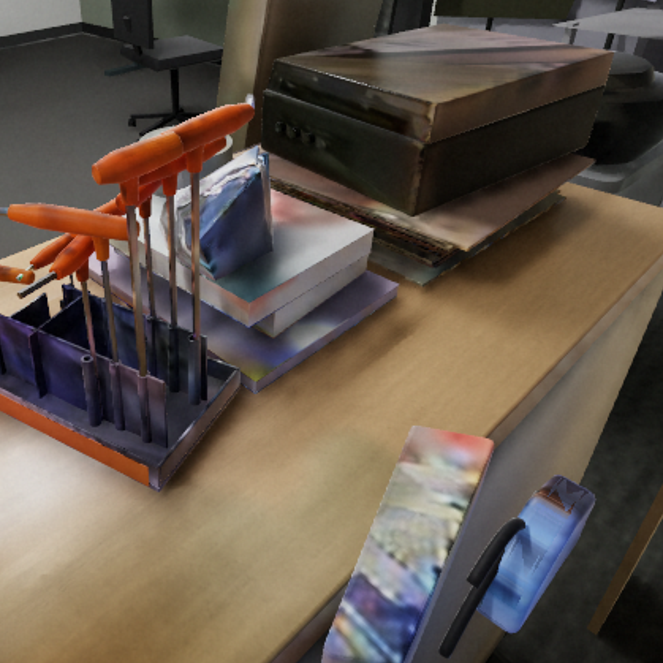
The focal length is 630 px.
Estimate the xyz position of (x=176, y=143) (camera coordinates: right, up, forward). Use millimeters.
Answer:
(-93, 112, 352)

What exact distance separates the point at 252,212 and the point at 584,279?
386 millimetres

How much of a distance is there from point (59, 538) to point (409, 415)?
0.930ft

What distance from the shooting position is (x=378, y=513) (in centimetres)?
45.6

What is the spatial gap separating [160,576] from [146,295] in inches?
11.51

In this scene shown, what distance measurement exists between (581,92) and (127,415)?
0.65m

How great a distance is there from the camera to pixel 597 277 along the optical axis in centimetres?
75.2

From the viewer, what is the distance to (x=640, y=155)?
1.60 m

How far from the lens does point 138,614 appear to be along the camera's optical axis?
381 mm

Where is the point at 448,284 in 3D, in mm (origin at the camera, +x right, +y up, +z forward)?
(110, 56, 712)

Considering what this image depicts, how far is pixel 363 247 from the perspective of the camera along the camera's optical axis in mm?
636

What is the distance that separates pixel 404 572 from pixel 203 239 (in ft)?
0.88

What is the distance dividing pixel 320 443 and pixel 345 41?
67.3cm

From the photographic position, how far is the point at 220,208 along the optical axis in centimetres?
50.4

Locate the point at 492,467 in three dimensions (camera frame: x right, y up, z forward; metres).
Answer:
(0.125, -0.111, 0.617)

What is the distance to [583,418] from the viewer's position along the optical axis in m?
0.90

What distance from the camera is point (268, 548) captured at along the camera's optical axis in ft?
1.42

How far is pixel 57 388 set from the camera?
1.606 feet
